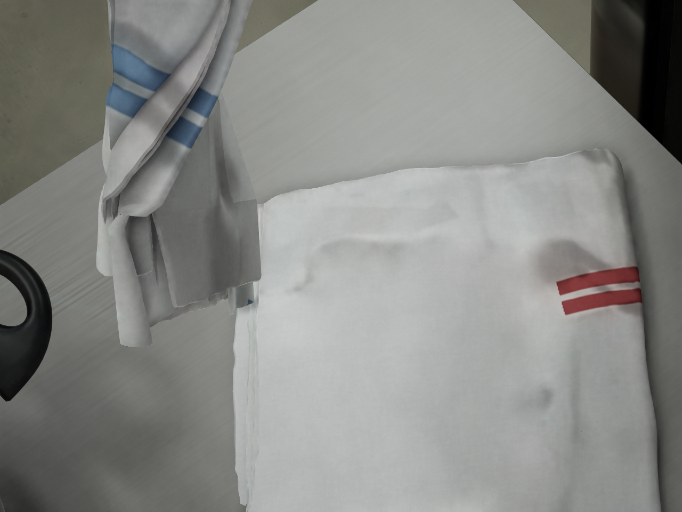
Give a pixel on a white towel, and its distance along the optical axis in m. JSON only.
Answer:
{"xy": [189, 165], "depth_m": 0.802}

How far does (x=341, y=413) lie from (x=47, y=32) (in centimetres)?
140.8

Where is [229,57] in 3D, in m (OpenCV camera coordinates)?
(-0.042, -0.075, 0.750)

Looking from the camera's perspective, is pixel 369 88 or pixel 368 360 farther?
pixel 369 88

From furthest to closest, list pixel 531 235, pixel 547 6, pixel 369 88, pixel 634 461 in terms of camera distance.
pixel 547 6, pixel 369 88, pixel 531 235, pixel 634 461

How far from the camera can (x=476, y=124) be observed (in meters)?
1.130

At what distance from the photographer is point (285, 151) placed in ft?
3.717

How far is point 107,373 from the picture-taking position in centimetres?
107.1

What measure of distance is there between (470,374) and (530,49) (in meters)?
0.217

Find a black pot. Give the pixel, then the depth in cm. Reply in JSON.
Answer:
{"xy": [23, 357], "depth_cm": 96.1}

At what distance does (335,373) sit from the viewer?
105.0 cm

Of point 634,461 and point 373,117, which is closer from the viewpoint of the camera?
point 634,461

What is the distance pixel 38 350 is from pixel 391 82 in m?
0.296

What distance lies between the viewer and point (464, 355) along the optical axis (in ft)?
3.437

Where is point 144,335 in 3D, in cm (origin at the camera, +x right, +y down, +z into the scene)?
(-7.7, 3.1, 77.5)

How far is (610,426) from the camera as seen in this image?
1015 mm

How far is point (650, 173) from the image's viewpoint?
1102 millimetres

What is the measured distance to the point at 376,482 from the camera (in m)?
1.018

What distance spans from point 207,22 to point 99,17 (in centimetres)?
165.1
